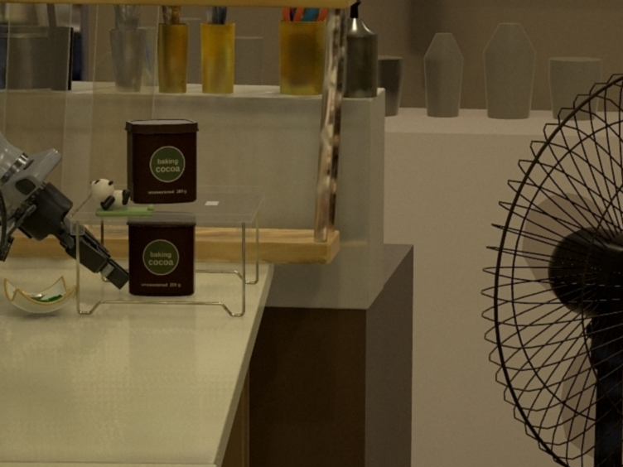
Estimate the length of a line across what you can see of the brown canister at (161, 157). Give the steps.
Real span ~ 9.8 cm
Edge pixels: (161, 133), (161, 203)
Span in the image = 203 - 133 = 70 px
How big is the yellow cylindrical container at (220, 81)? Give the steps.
Real span ~ 10.9 cm
Edge pixels: (217, 24), (217, 93)
Span in the image = 93 - 24 = 69 px
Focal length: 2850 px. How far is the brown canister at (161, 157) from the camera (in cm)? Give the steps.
Distance = focal length * real span / span in the image = 2850 * 9.8 / 70 = 399.0 cm
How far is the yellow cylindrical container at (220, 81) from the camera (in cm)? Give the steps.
Distance = focal length * real span / span in the image = 2850 * 10.9 / 69 = 450.2 cm
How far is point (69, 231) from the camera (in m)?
3.97
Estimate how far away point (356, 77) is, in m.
4.46
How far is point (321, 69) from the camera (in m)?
4.51
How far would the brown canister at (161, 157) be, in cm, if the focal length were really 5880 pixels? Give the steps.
Distance = focal length * real span / span in the image = 5880 * 9.8 / 70 = 823.2 cm
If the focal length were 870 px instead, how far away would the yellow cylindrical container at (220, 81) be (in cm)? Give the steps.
Distance = focal length * real span / span in the image = 870 * 10.9 / 69 = 137.4 cm
